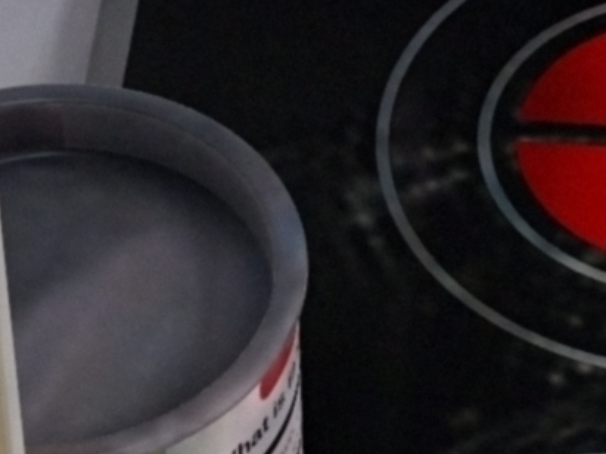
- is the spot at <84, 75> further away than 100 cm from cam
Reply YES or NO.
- NO
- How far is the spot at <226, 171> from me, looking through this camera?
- 58 cm
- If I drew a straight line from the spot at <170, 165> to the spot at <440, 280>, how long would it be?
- 7 cm
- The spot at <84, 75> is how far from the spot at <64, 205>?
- 9 cm
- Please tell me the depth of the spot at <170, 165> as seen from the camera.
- 59 cm
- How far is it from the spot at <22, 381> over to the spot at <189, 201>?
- 4 cm
